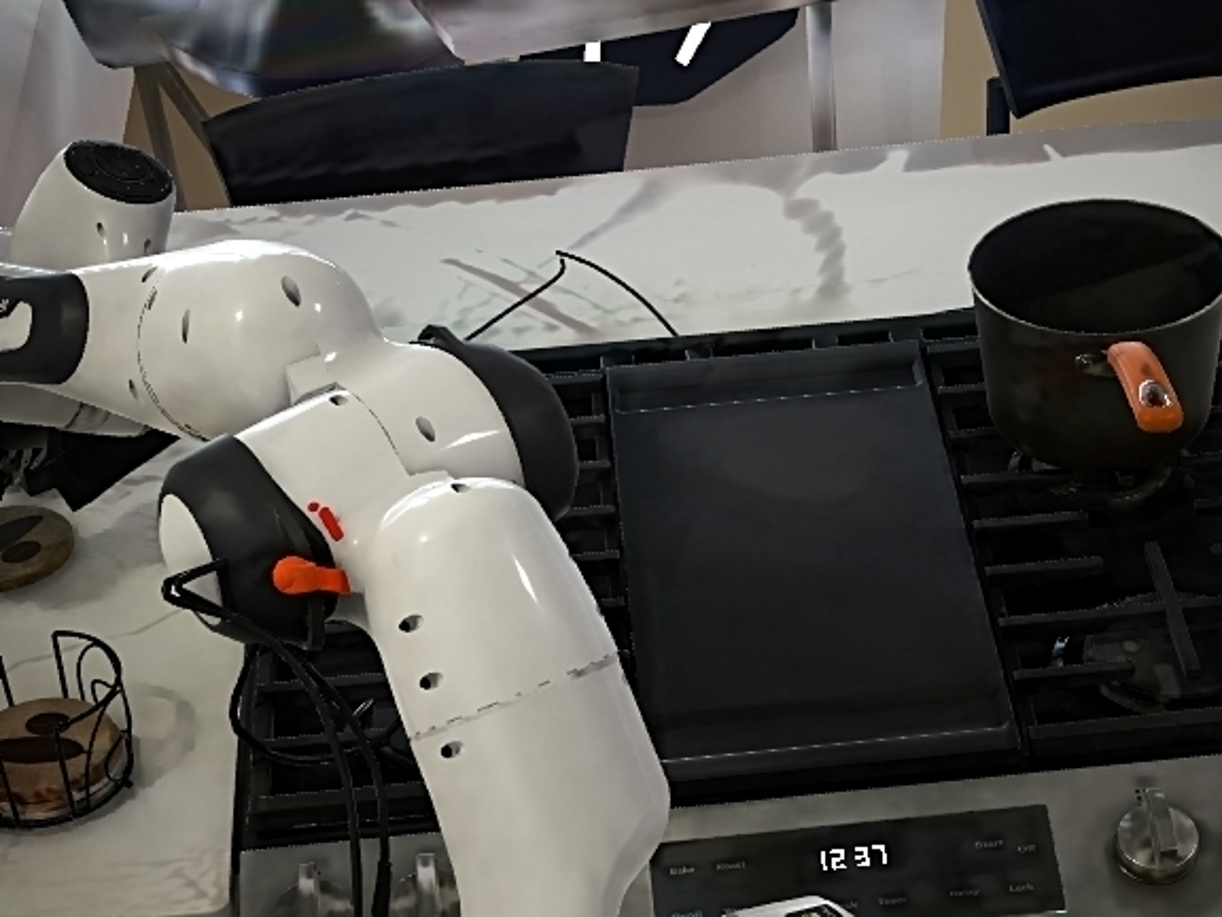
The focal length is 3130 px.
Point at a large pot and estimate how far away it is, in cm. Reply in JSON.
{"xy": [1129, 325], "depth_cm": 235.5}
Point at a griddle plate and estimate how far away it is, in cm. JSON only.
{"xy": [860, 633], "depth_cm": 210.0}
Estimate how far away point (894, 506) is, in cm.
222.4
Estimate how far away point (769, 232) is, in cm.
263.1
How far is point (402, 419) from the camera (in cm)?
155.9
